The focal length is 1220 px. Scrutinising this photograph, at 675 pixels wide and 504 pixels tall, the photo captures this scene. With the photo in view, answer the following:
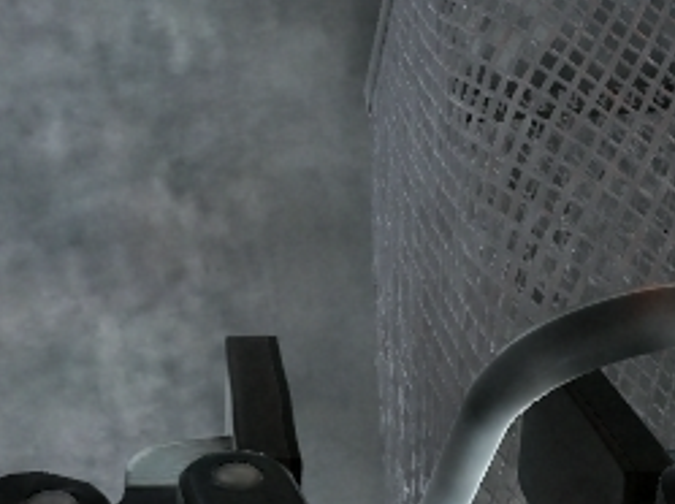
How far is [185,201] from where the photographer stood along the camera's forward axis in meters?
0.249

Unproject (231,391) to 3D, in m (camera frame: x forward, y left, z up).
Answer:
(0.147, 0.013, -0.017)

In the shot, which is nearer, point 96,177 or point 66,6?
point 66,6

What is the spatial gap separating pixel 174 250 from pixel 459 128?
109 millimetres

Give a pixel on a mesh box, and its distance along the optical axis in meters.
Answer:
(508,14), 0.236 meters

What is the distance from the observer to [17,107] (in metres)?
0.219

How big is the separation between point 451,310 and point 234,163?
10.4 centimetres

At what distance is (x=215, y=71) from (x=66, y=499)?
0.425ft

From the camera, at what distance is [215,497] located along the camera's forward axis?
0.116m

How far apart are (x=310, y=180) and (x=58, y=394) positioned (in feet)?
0.231

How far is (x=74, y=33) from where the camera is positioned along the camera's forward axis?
21.2 centimetres

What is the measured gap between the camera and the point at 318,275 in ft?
0.880

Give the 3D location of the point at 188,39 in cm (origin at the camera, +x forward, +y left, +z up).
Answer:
(22.1, 2.7, 3.9)

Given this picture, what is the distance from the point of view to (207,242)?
25.5 cm

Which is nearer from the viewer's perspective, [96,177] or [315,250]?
[96,177]

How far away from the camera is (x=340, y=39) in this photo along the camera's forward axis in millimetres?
233

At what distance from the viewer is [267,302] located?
0.871 ft
